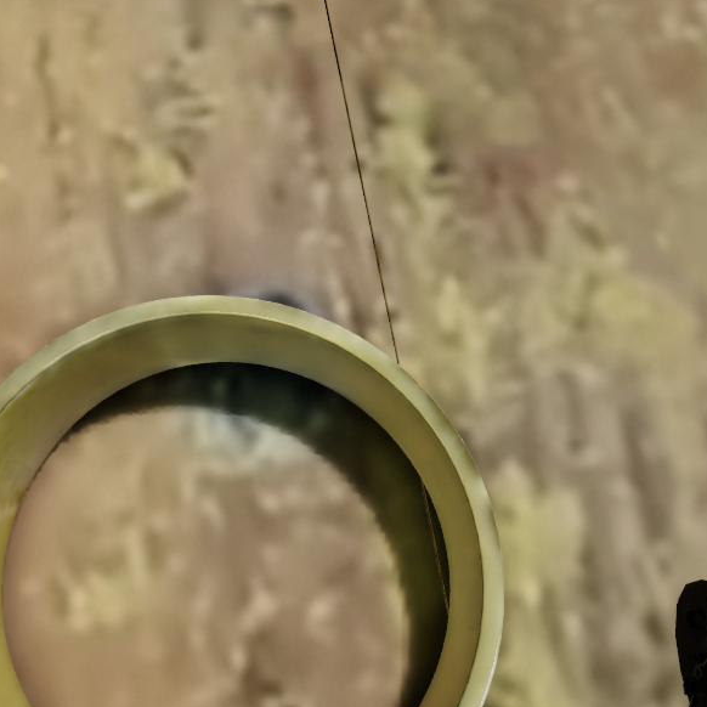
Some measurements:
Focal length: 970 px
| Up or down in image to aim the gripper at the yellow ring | up |
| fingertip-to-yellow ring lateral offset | left 19 millimetres |
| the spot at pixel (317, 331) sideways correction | right 6 millimetres |
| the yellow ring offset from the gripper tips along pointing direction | 15 millimetres |
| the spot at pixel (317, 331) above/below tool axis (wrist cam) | up 22 millimetres |
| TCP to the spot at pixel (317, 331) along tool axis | 12 millimetres |
